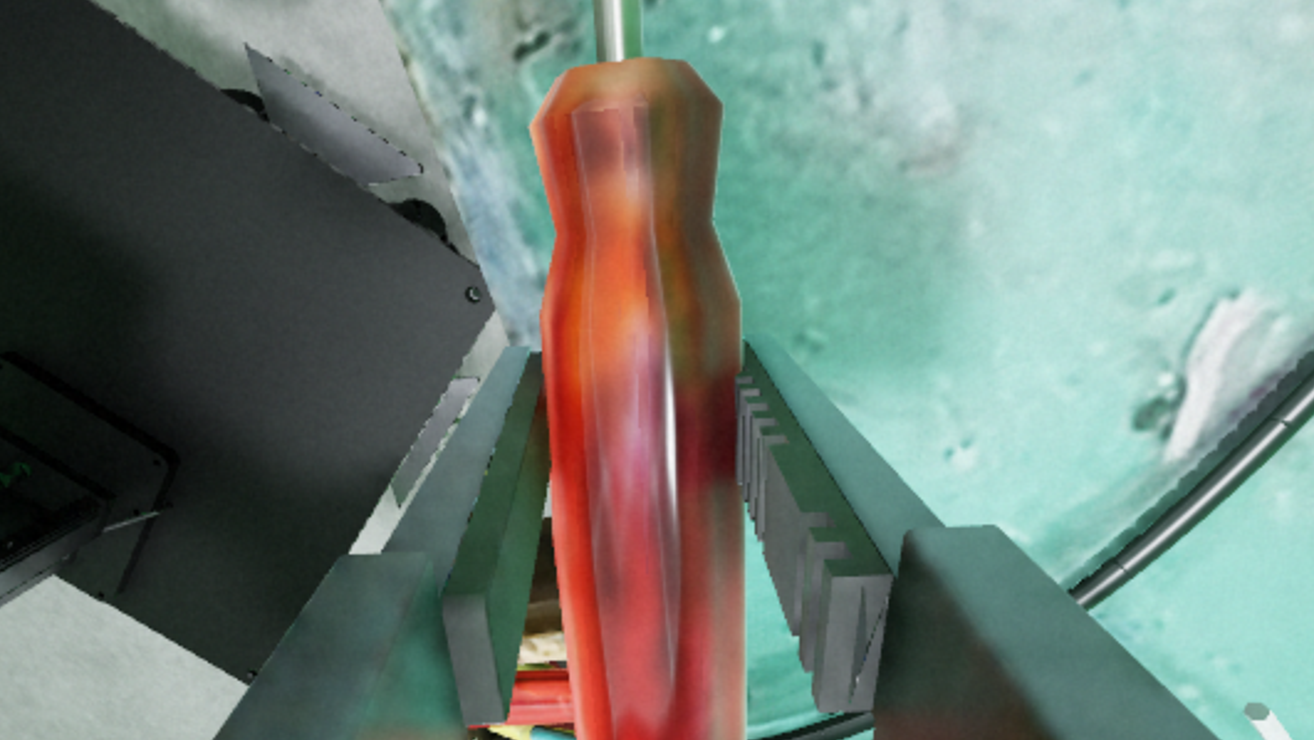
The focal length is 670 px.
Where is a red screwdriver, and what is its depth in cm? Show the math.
Position in the image: (666, 414)
Edge pixels: (547, 278), (730, 269)
Span in pixels = sqrt((730 - 547)^2 + (278 - 269)^2) = 183 px
Actual span ≈ 2.1 cm
Depth = focal length * actual span / span in pixels = 670 * 2.1 / 183 = 7.7 cm
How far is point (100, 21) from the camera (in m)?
0.47
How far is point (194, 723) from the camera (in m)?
1.19
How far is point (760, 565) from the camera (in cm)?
15.2
